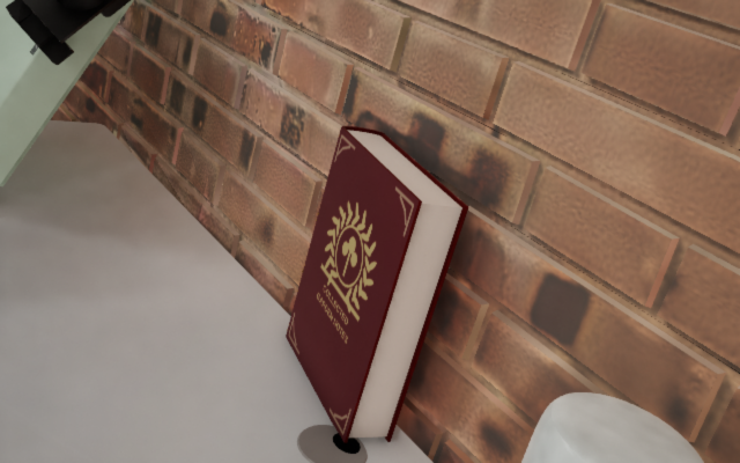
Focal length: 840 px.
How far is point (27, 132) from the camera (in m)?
0.869
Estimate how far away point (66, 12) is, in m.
0.754
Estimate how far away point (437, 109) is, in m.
0.692
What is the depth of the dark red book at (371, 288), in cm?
67.4
